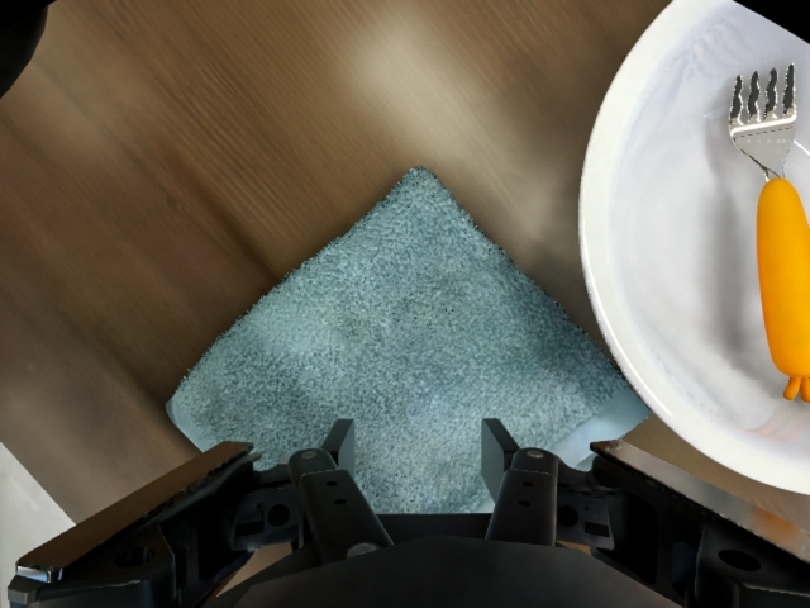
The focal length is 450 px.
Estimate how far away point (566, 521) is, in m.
0.121
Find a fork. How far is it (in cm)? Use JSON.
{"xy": [777, 289], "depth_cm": 19.9}
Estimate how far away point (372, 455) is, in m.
0.219
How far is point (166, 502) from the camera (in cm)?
9.4
